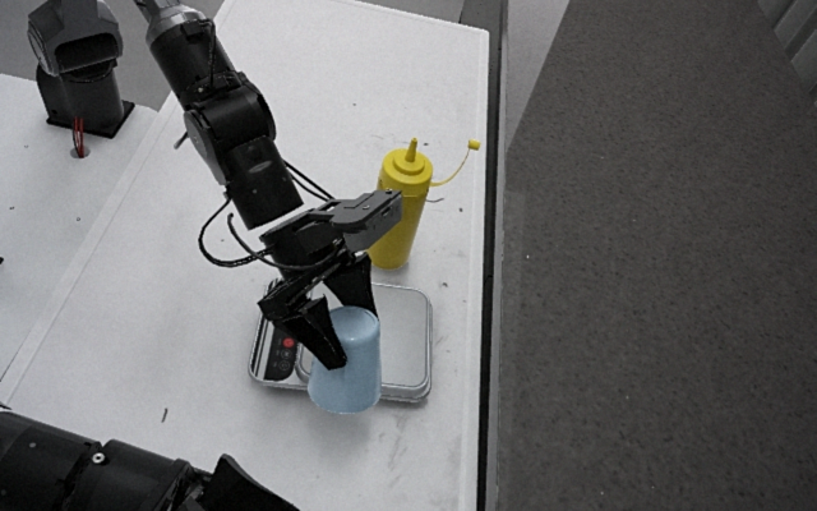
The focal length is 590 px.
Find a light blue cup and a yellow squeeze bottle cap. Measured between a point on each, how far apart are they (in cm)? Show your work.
Light blue cup: at (363, 377), depth ≈ 55.9 cm
Yellow squeeze bottle cap: at (406, 170), depth ≈ 66.5 cm
Gap in the image plane ≈ 21.4 cm
Depth gap = 66.5 - 55.9 = 10.6 cm
Distance = √(gap in the image plane² + depth gap²) = √(21.4² + 10.6²) = 23.9 cm
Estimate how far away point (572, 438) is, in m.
0.586
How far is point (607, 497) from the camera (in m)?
0.556
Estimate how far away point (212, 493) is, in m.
0.443
